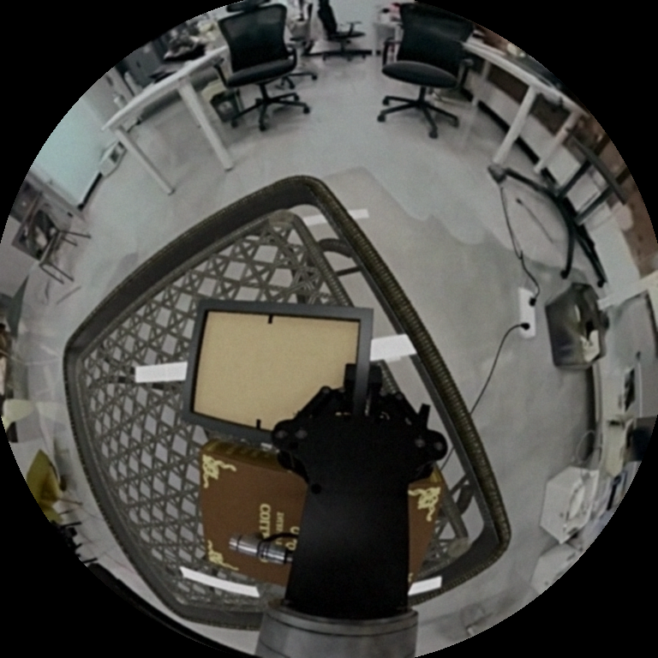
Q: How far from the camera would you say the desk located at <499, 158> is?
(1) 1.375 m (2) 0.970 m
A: 2
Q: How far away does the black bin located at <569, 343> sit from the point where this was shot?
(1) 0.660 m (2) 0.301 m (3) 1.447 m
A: 1
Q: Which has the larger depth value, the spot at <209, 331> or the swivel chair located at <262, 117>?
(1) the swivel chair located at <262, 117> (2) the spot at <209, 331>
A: 1
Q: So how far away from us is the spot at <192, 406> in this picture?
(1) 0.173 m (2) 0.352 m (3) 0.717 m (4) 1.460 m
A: 1
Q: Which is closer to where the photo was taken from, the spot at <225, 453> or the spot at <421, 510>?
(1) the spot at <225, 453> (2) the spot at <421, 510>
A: 2
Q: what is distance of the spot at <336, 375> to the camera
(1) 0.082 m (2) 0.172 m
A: 2
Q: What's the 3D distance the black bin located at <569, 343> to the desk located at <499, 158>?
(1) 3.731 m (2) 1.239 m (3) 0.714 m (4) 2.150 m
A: 2
